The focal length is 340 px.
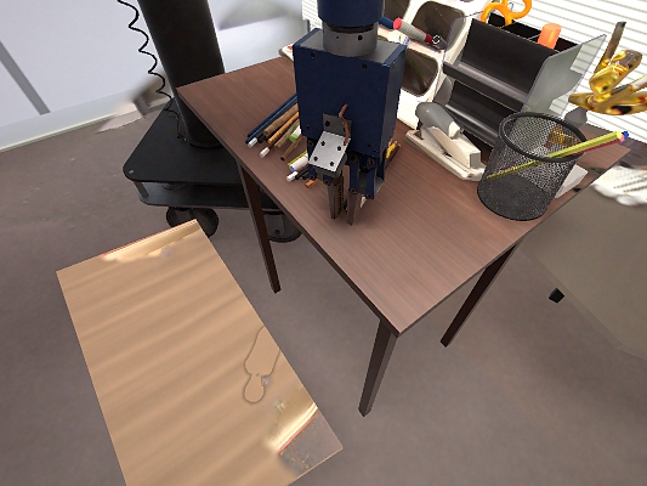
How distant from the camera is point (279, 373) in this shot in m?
0.561

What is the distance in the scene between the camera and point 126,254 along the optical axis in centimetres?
72.1

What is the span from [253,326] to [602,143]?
1.811 ft

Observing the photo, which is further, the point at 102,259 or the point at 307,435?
the point at 102,259

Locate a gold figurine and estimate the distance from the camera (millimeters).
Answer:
(612, 95), 342 millimeters

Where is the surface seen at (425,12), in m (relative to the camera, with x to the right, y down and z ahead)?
(0.154, -0.346, 0.502)

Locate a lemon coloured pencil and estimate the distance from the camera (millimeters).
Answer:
(602, 139), 295 millimeters

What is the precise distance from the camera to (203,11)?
2.707ft

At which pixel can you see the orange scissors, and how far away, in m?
(504, 11), 0.407 m

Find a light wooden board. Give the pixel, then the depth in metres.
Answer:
(242, 408), 0.532 metres

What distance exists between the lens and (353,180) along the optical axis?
1.121 ft

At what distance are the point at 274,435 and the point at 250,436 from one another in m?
0.036

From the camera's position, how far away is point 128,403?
1.779 ft

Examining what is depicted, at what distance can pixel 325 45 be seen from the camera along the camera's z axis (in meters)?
0.252

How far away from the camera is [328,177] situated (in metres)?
0.357

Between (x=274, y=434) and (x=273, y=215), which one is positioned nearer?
(x=274, y=434)

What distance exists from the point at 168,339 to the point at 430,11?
68.6 centimetres

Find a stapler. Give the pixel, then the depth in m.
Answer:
[435, 135], 0.471 m

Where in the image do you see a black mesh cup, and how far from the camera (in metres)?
(511,210), 0.399 metres

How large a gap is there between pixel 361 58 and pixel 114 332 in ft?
2.027

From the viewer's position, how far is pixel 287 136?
0.511m

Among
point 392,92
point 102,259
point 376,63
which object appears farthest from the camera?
point 102,259

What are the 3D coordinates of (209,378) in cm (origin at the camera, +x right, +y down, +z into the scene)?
(-18.8, 22.4, 56.4)
